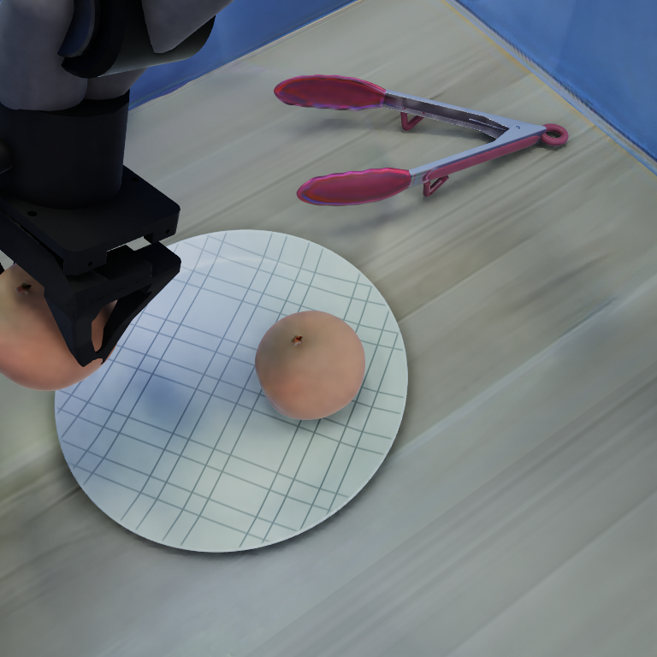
- Can you tell if the orange near <323, 352> is more than 200 mm away from the camera?
(A) No
(B) Yes
- (B) Yes
- How far does the camera sit from the point at <273, 85>?
(A) 687 mm
(B) 354 mm
(C) 1333 mm
- (A) 687 mm
- Which is the more distant of the point at <347, 247> and the point at <326, 618>?
(A) the point at <347, 247>
(B) the point at <326, 618>
- (A) the point at <347, 247>
- Depth reading at the point at <582, 371>?
(A) 2910 mm
(B) 1650 mm
(C) 531 mm
(D) 936 mm
- (C) 531 mm
- does the point at <186, 456> exceed 1200 mm in distance from the camera
(A) Yes
(B) No
- (B) No
- Depth reading at the point at <198, 482>?
(A) 318 mm
(B) 779 mm
(C) 497 mm
(D) 1221 mm
- (C) 497 mm
- Report the depth value at the point at <626, 461>.
(A) 720 mm
(B) 1043 mm
(C) 343 mm
(D) 497 mm
- (D) 497 mm
